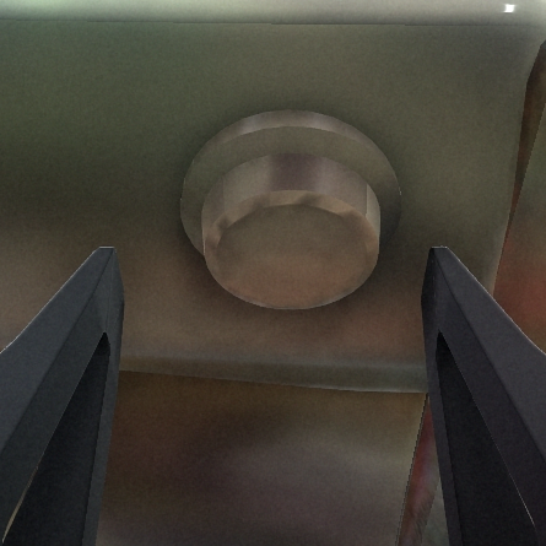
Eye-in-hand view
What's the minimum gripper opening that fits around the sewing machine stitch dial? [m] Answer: 0.036 m
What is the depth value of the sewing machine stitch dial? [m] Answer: 0.128 m
